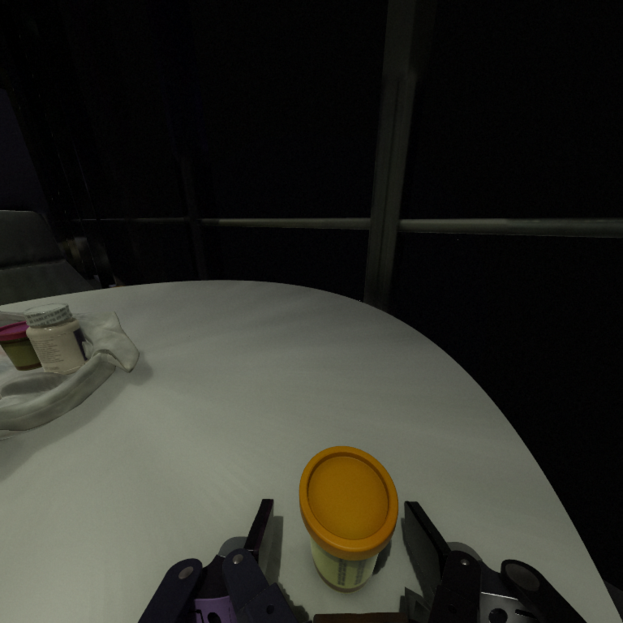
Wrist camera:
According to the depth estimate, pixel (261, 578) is 3.6 inches from the camera.
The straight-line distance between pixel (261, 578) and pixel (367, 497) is 2.3 inches.
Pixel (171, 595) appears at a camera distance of 3.3 inches.
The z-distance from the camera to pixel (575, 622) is 3.0 inches.
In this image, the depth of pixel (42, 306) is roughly 11.5 inches.
